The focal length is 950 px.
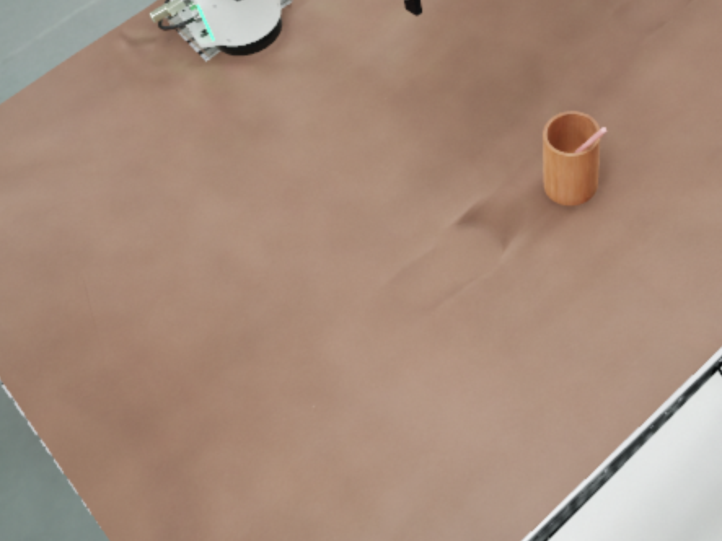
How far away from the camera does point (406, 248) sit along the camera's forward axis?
1442 millimetres

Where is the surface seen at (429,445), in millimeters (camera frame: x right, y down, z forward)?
(92, 236, 1278)

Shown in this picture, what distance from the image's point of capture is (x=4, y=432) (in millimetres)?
2266

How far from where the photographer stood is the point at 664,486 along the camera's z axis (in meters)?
1.207

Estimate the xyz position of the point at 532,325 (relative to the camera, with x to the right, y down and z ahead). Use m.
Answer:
(0.242, 0.077, 1.341)

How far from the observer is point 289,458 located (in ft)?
4.282

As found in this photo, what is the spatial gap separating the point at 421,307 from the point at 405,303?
0.99 inches

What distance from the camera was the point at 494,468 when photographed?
1.246 m

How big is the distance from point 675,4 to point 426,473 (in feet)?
2.984

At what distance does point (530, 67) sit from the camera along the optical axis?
1578 mm

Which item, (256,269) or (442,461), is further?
(256,269)

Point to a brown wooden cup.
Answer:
(559, 134)

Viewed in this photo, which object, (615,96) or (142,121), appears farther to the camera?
(142,121)

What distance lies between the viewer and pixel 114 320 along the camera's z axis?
1471mm

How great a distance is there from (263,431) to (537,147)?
24.03 inches

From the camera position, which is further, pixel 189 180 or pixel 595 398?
pixel 189 180

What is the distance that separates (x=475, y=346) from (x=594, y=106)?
1.512 ft

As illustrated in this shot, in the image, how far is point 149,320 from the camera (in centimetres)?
146.0
